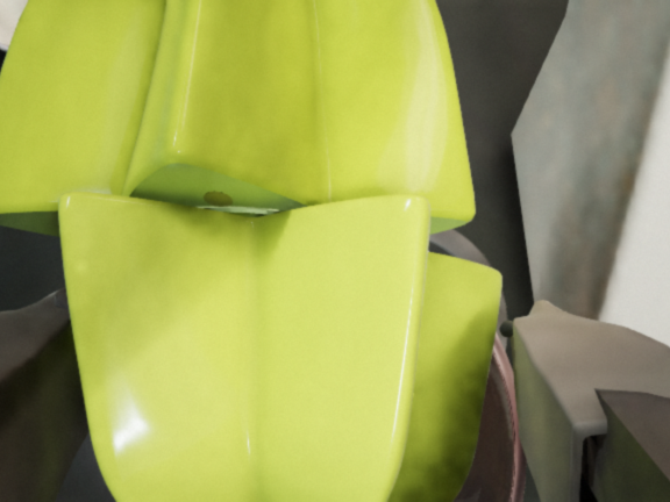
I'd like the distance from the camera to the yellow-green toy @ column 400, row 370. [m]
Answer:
roughly 0.071 metres
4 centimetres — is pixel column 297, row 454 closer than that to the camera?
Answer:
nope
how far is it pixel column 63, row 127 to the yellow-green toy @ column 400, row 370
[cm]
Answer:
roughly 4.2 centimetres
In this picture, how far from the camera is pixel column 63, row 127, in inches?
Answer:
roughly 3.4 inches
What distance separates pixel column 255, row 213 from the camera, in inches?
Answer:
roughly 3.2 inches
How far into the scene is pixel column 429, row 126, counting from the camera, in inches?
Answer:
roughly 3.4 inches
